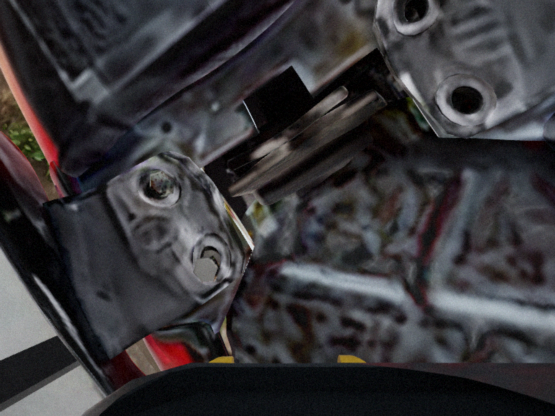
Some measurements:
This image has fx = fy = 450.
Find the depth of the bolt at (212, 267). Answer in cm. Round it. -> About 18 cm.
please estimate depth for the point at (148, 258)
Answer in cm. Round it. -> About 18 cm.
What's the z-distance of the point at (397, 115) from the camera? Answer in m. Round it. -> About 0.19 m.
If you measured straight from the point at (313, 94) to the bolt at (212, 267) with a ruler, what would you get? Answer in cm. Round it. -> About 8 cm.
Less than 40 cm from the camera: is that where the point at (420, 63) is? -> Yes.
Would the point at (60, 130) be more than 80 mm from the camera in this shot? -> Yes.
